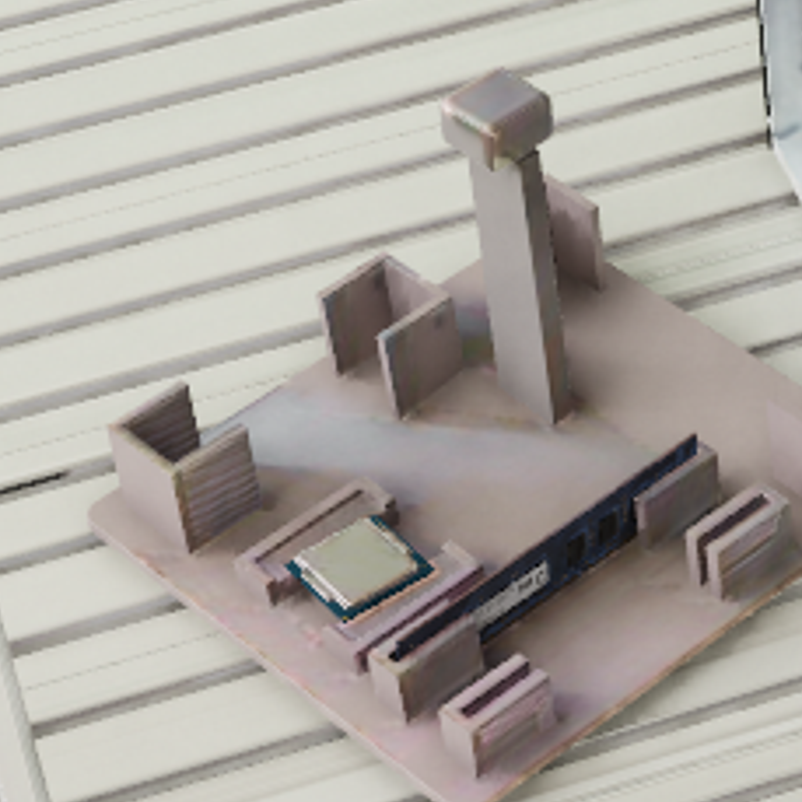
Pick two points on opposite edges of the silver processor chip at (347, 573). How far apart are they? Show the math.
Physical size ≈ 3.7 cm
Edge pixels: (312, 594), (405, 541)
Size in pixels = √((405 - 312)² + (594 - 541)²) = 107 px
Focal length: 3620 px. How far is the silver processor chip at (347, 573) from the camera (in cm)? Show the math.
Depth = focal length × physical size / size in pixels = 3620 × 3.7 / 107 = 125.2 cm
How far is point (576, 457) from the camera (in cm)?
128.8
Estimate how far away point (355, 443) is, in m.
1.297
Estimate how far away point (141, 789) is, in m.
1.200
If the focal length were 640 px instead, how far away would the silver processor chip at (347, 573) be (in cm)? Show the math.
Depth = focal length × physical size / size in pixels = 640 × 3.7 / 107 = 22.1 cm
